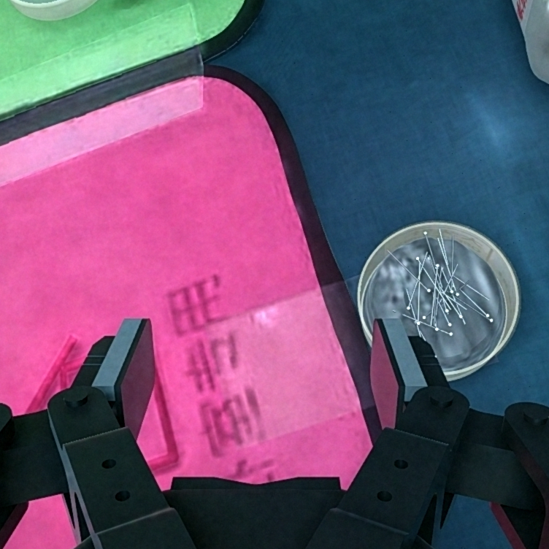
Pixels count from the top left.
Find the real distance, not the image one, between the point at (397, 447) and the point at (171, 199).
A: 76.4 cm B: 20.1 cm C: 149.0 cm D: 39.2 cm
B
Find the real distance, not the image one, between the point at (263, 418) and the point at (317, 468).
A: 11.1 cm B: 21.7 cm C: 2.9 cm D: 5.6 cm
C
Find the real distance, not the image one, between the point at (217, 273) and the point at (50, 206).
A: 2.0 cm B: 1.0 cm C: 4.2 cm D: 8.8 cm
D
Estimate how far from the lens the point at (397, 447) is.
A: 6.1 cm B: 12.0 cm C: 23.6 cm D: 3.1 cm
B
distance camera the point at (317, 468)
A: 25.8 cm B: 13.4 cm
A
How far back from the lens is the point at (50, 206)?
A: 60.1 cm B: 117.7 cm C: 30.7 cm D: 230.5 cm
C
